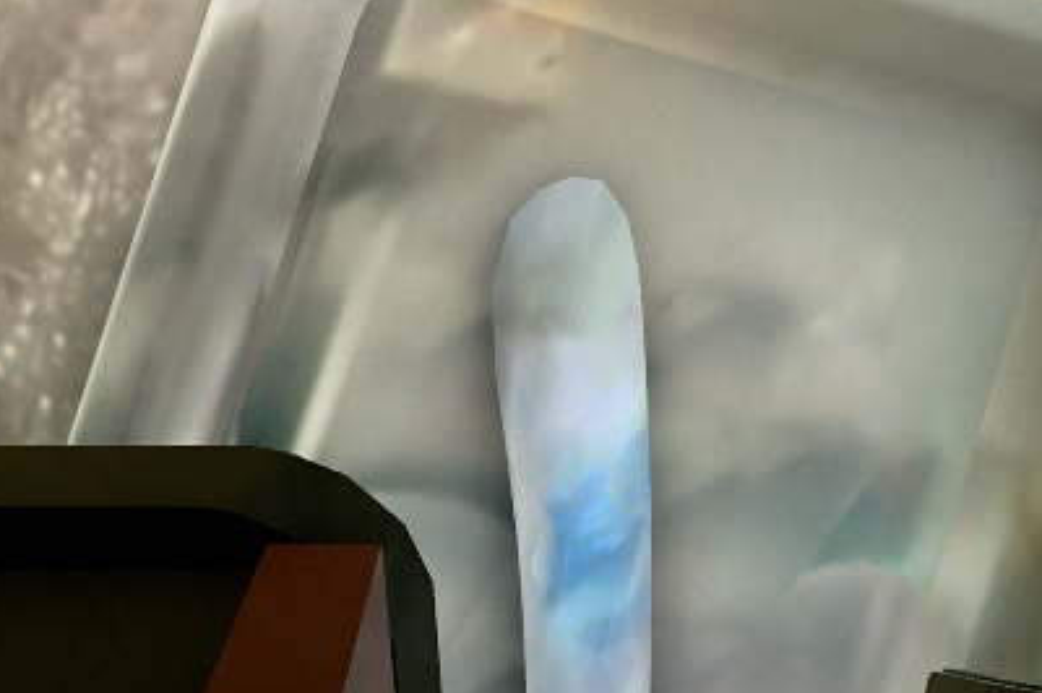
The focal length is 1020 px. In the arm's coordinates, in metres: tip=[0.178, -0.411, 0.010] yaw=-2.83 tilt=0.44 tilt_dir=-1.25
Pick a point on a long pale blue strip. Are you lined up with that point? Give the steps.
Long pale blue strip: pixel (597, 470)
Spot straight below the gripper: (588, 535)
Offset right in the picture: about 0.002 m
Offset up in the picture: about 0.013 m
Picture right, in the arm's axes = (cos(yaw), sin(yaw)) = (cos(-2.83), sin(-2.83)) = (-0.952, -0.307)
Picture up, in the arm's axes = (-sin(yaw), cos(yaw)) = (0.307, -0.952)
Move = offset right * picture right + offset up * picture up = 0.002 * (-0.952, -0.307) + 0.013 * (0.307, -0.952) = (0.002, -0.013) m
Goal = tip + move = (0.178, -0.411) + (0.002, -0.013) = (0.180, -0.424) m
Length of the move = sqrt(0.002^2 + (-0.013)^2) = 0.013 m
Lined up (within 0.02 m)? 0.013 < 0.02, so yes
